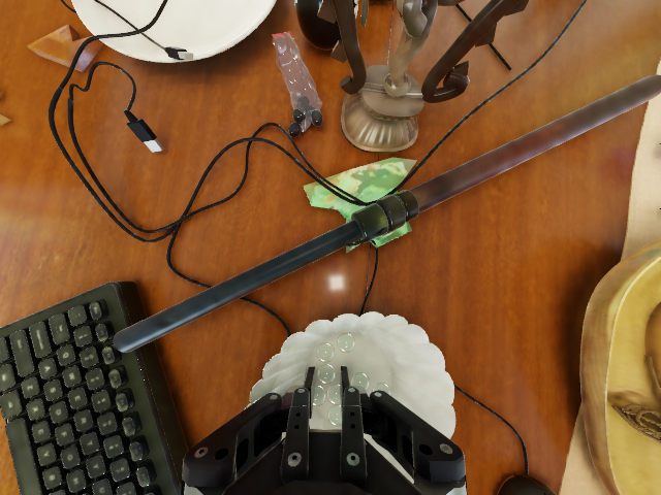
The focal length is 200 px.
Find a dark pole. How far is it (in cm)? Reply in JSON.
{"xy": [497, 161], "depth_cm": 17.0}
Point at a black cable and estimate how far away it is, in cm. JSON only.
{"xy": [79, 150], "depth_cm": 18.9}
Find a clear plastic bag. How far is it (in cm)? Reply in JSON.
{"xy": [285, 59], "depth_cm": 18.2}
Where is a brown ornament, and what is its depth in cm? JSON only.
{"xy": [390, 114], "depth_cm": 17.3}
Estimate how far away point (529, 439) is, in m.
0.188
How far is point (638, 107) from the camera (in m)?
0.224
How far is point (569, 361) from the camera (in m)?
0.195
